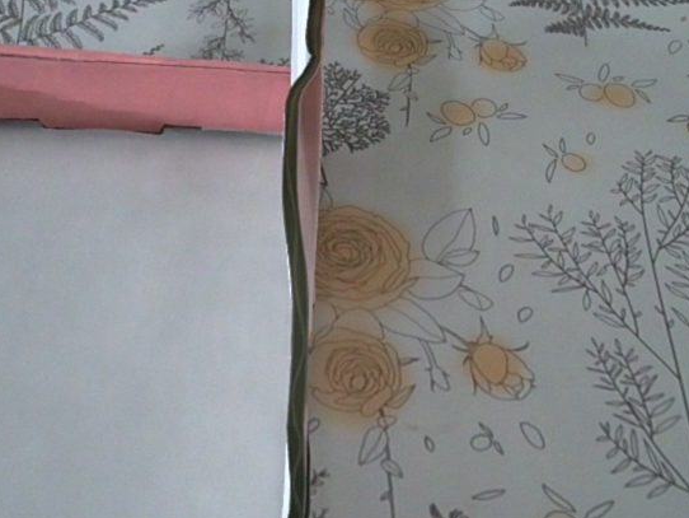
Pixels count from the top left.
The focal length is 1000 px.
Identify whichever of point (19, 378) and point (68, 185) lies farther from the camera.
point (68, 185)
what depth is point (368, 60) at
35.8cm
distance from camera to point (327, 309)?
28.1cm
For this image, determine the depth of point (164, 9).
36.6cm
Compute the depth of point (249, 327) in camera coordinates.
27.2cm
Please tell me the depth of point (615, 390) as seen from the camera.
27.3cm
